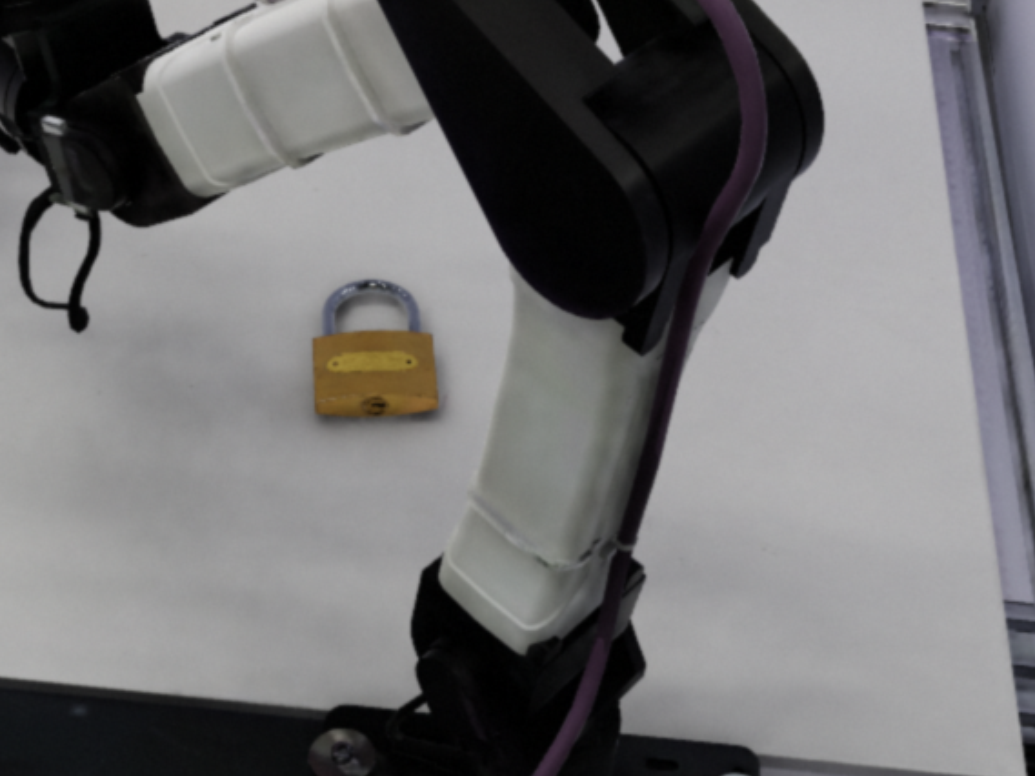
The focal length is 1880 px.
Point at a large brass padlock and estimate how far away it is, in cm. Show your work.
Position in the image: (344, 384)
Opposite edges: (312, 351), (432, 344)
Size in pixels = sqrt((432 - 312)**2 + (351 - 344)**2) = 120 px
Physical size ~ 6.6 cm
Distance from the camera = focal length * physical size / size in pixels = 1880 * 6.6 / 120 = 103.4 cm
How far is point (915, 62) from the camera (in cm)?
131.0
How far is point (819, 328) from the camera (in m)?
1.108
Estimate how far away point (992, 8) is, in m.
1.434
